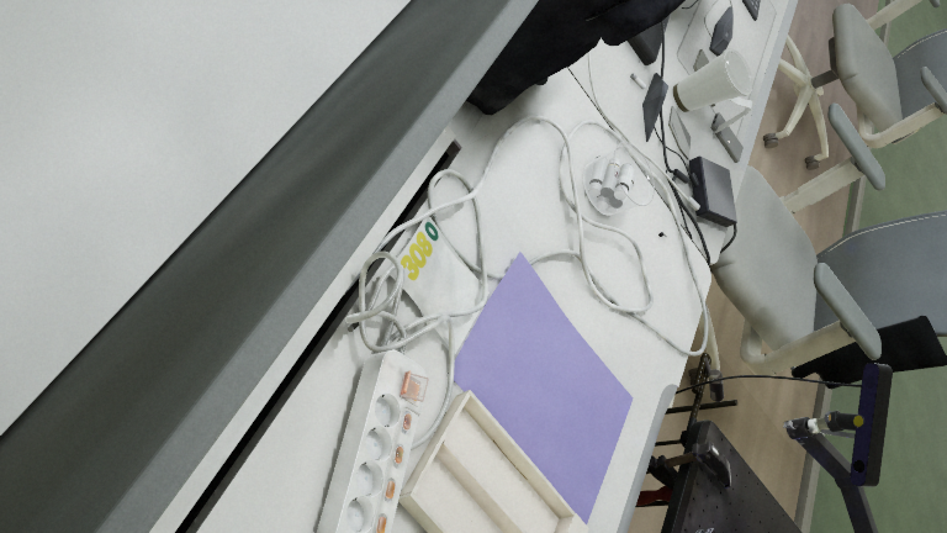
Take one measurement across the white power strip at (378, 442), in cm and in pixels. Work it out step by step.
Physical span: about 8.2 cm
Edge pixels: (344, 433), (410, 452)
Span in pixels = sqrt((410 - 344)^2 + (452 - 433)^2) = 69 px
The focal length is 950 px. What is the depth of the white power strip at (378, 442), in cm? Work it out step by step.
Depth = focal length * physical span / span in pixels = 950 * 8.2 / 69 = 112.9 cm
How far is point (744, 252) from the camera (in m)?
2.615
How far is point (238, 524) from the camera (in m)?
0.977
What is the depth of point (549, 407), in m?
1.384
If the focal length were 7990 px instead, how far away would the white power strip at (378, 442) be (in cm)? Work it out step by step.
Depth = focal length * physical span / span in pixels = 7990 * 8.2 / 69 = 949.5 cm
